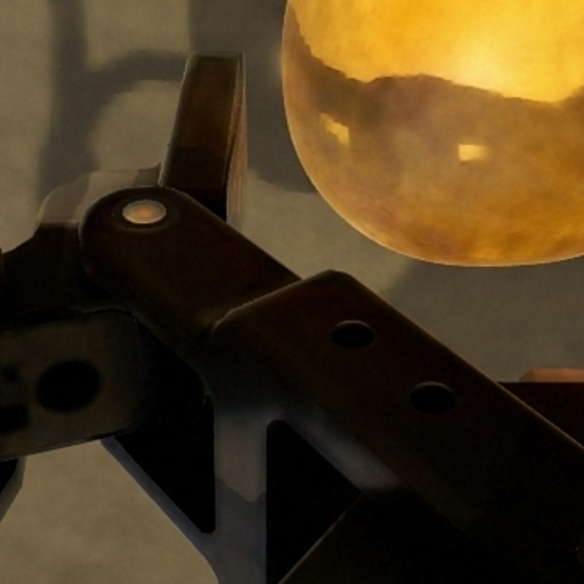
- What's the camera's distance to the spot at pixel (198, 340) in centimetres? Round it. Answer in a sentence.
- The depth is 10 centimetres.
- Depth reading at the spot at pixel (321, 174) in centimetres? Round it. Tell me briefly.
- Depth: 17 centimetres.
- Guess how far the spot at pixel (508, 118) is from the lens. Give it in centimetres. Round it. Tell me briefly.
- Approximately 15 centimetres.
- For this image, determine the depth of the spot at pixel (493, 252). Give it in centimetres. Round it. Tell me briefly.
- Close to 17 centimetres.
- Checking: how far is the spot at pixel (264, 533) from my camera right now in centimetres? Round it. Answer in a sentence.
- That's 10 centimetres.
